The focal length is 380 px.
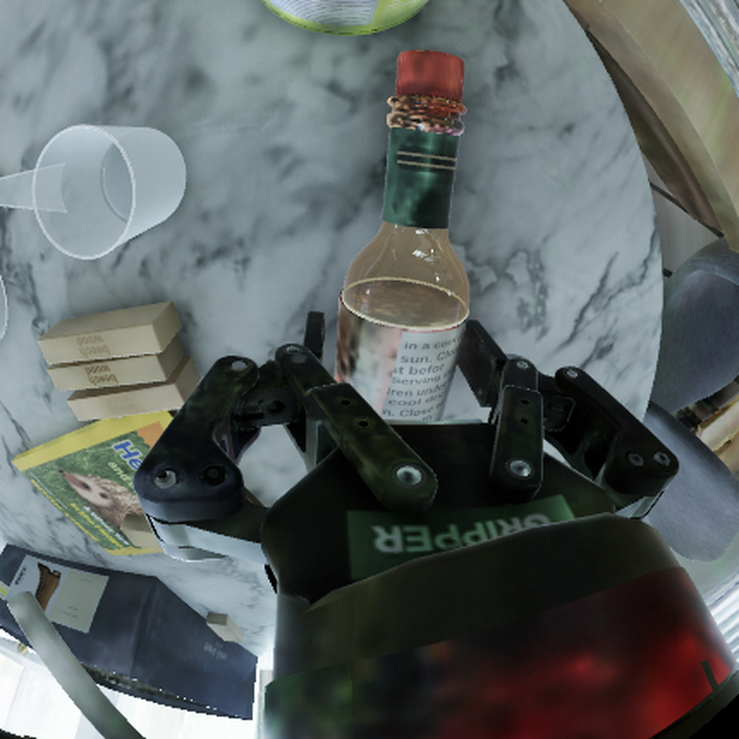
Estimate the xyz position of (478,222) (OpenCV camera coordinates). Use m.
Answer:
(0.049, -0.063, 0.156)

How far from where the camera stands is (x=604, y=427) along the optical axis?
10.5cm

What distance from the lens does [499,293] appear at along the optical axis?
0.577 ft

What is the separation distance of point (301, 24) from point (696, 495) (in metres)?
0.74

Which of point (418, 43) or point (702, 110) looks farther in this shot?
point (702, 110)

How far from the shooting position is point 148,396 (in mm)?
161

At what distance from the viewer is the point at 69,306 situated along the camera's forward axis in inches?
6.24

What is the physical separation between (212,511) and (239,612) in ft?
1.32

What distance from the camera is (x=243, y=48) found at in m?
0.11

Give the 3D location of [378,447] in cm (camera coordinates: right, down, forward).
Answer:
(0.2, 1.7, 8.1)

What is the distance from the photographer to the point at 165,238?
14.6cm

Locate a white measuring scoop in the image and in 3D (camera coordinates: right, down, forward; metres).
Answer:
(109, 165), at (-0.114, -0.084, 0.122)

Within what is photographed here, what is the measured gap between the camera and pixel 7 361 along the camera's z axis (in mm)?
173

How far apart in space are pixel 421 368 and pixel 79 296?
17.2 centimetres

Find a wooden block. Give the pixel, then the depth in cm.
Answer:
(67, 339), 14.2 cm

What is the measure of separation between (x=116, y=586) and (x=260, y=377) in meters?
0.37

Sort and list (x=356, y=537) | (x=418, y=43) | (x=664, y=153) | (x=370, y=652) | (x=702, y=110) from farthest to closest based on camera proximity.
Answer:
(x=664, y=153) → (x=702, y=110) → (x=418, y=43) → (x=356, y=537) → (x=370, y=652)

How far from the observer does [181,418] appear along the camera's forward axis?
8.6 cm

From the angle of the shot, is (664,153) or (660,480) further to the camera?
(664,153)
